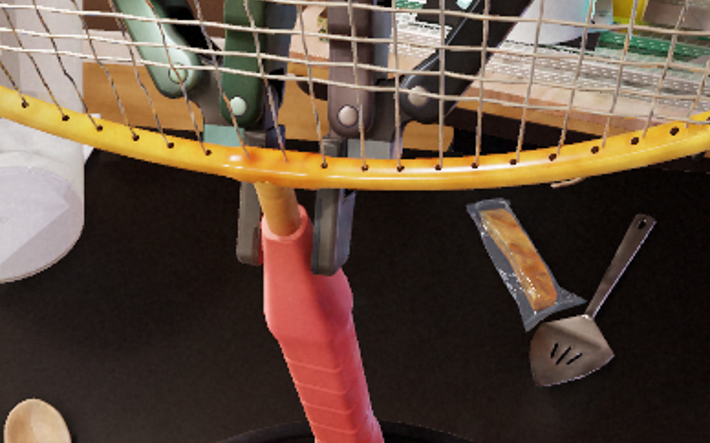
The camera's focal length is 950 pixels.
The badminton racket at pixel (288,237) has a depth from the camera of 10 inches.
The slotted metal utensil at pixel (579,337) has a depth from the camera of 33 inches.
The spot at pixel (606,105) has a depth from the camera of 43 inches.
The spot at pixel (242,169) has a depth from the camera of 9 inches.
